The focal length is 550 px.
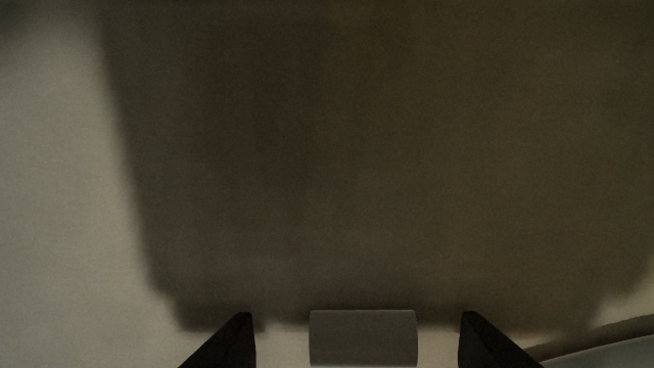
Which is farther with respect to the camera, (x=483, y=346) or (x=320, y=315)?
(x=320, y=315)

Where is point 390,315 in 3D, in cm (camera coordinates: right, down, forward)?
(1.4, 2.8, 11.7)

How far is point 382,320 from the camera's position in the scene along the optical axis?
0.379ft

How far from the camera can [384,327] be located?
4.49 inches

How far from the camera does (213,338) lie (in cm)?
10.1

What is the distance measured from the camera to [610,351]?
0.12m

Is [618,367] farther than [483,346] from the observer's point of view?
Yes

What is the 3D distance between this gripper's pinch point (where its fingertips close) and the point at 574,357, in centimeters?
4.8

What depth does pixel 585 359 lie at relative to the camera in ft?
0.39

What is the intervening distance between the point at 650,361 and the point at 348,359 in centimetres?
6.3

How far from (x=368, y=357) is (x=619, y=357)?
5.4 cm

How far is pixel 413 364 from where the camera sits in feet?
0.38

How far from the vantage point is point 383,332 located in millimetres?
114

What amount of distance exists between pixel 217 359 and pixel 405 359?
41mm

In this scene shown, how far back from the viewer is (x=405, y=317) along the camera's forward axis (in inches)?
4.56

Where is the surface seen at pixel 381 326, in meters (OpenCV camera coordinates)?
(0.011, 0.030, 0.114)

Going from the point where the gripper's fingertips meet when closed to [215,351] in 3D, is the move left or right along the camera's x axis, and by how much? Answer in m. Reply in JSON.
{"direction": "left", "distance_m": 0.026}

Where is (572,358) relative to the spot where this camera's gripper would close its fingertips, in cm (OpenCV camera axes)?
(4.8, 0.6, 0.2)

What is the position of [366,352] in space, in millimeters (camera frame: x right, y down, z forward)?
(8, 35, 113)

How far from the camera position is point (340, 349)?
0.11 m

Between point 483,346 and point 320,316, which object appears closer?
point 483,346

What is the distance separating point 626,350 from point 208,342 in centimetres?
8.7
